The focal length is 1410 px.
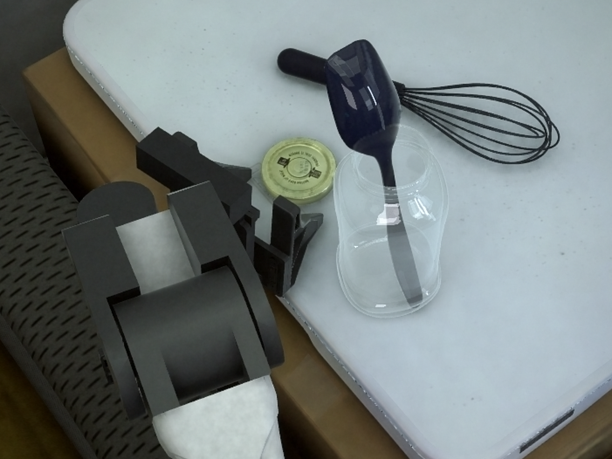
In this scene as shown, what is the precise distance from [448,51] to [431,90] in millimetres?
79

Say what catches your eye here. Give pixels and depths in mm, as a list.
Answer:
- gold jar lid (310,182): 1205 mm
- whisk (400,87): 1230 mm
- clear jar (392,286): 1099 mm
- dark blue spoon (364,97): 993 mm

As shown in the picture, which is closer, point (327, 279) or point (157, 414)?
point (157, 414)

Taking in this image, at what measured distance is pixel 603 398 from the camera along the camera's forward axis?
1.13 metres

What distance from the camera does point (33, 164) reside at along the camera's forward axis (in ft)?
4.26

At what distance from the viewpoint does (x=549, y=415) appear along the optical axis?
1093mm

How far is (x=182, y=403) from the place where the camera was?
3.838 ft

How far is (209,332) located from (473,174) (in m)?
0.52

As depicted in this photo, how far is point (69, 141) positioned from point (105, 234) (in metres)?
0.56

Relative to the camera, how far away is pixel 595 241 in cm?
117.7

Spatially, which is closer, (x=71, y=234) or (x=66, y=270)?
(x=71, y=234)

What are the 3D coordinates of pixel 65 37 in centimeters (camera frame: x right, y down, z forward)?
(-22.5, -18.0, 131.8)

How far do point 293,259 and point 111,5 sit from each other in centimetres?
35.5

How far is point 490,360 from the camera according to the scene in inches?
44.05

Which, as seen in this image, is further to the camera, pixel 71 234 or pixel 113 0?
pixel 113 0

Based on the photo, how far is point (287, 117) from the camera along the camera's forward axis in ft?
4.12

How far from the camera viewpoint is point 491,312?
1143 mm

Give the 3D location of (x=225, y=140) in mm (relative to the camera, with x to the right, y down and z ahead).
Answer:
(-71, -78, 1245)
